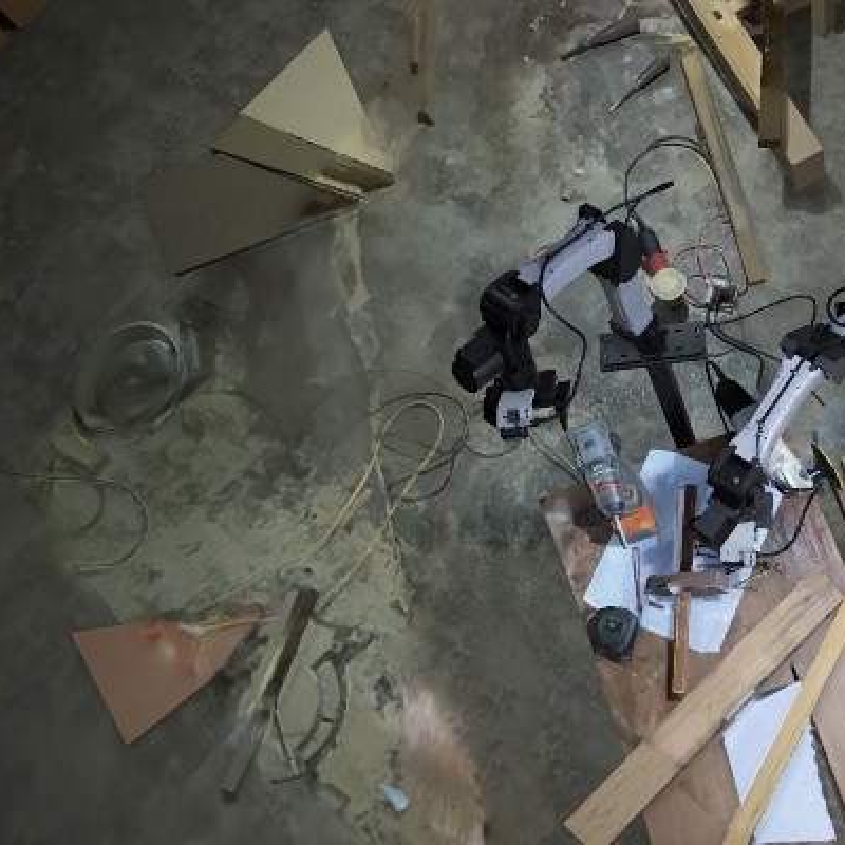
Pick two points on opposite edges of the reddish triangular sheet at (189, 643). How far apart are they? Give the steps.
Physical size: about 49.9 cm
Edges: (99, 689), (247, 614)
Apparent size = sqrt((247 - 99)^2 + (689 - 614)^2) = 166 px
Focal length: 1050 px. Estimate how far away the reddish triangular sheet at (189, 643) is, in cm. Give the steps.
Depth = focal length * physical size / apparent size = 1050 * 49.9 / 166 = 315.6 cm
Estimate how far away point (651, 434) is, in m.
2.948
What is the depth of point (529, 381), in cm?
163.3
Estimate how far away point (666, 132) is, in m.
3.305
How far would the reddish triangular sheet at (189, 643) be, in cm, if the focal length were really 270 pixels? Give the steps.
Depth = focal length * physical size / apparent size = 270 * 49.9 / 166 = 81.2 cm
